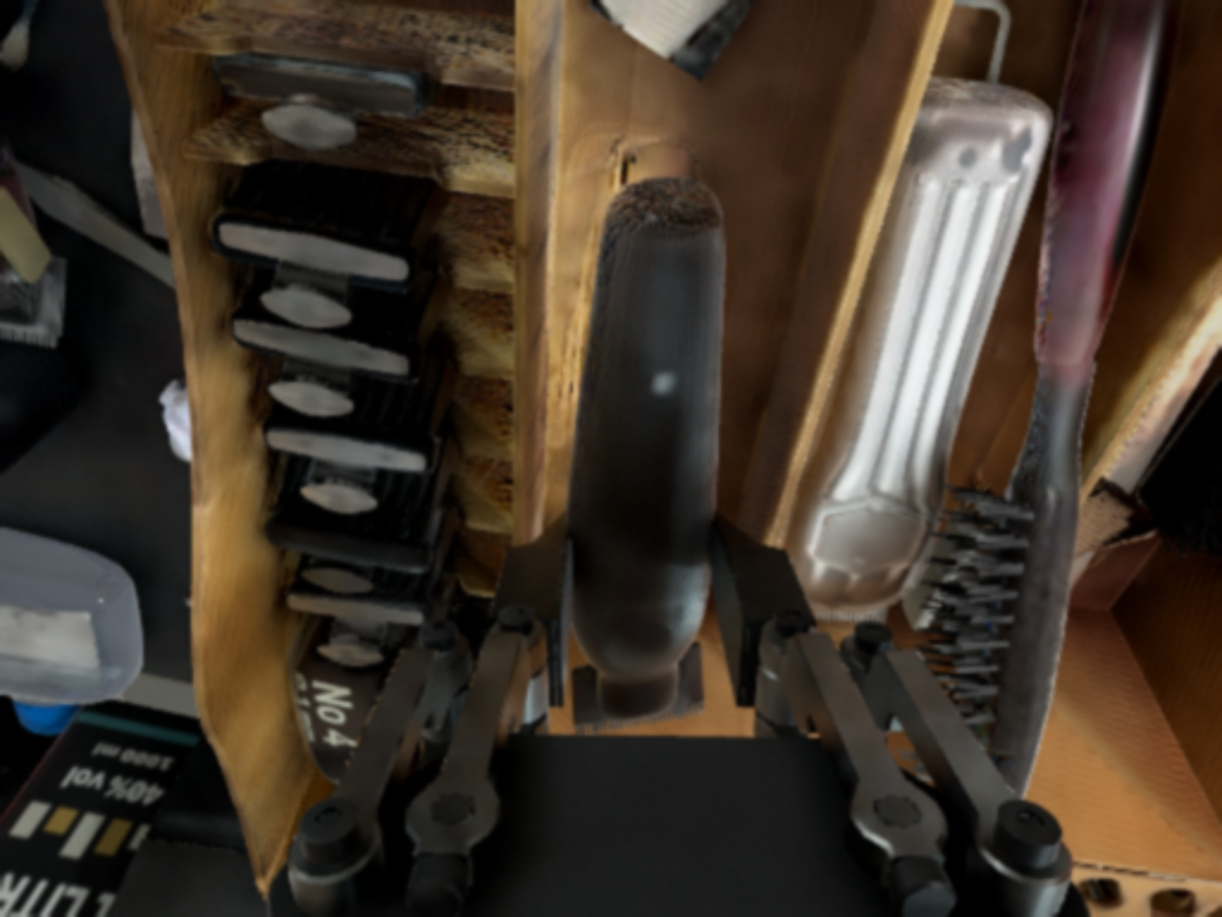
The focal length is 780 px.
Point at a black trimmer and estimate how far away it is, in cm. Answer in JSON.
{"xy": [659, 493], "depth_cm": 16.6}
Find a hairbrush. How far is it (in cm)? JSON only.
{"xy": [1118, 111], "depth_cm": 17.2}
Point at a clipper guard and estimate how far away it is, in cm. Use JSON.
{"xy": [328, 122], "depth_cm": 17.0}
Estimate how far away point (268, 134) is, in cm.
18.6
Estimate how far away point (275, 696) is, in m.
0.27
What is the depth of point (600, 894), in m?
0.09
